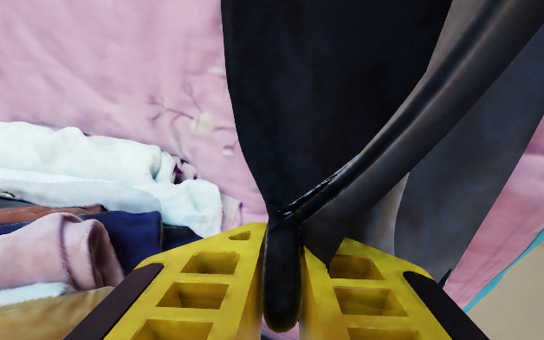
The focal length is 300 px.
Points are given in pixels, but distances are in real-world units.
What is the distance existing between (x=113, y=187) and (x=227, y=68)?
16.6cm

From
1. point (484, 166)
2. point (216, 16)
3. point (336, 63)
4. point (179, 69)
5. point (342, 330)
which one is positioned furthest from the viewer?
point (179, 69)

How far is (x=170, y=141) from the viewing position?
0.317 metres

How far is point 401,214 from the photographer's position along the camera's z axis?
0.147 m

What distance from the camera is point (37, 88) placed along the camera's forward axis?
344 millimetres

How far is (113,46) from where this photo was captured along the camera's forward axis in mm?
276

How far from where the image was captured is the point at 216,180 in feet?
1.021

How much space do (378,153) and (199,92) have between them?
0.233 metres

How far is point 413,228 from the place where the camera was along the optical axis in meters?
0.164

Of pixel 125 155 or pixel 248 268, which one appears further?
pixel 125 155

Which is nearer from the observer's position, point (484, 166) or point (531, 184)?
point (484, 166)

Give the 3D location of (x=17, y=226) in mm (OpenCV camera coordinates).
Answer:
(-202, 45, 240)

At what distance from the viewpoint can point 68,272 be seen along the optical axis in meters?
0.206

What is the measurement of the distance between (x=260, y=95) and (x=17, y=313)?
199 mm

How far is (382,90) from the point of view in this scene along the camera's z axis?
0.197 metres

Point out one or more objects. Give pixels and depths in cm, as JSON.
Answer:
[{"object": "pink folded garment", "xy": [38, 229], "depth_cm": 20.8}]

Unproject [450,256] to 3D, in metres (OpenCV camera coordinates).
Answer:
(0.137, 0.066, 0.229)

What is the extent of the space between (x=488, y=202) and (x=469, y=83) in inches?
7.93
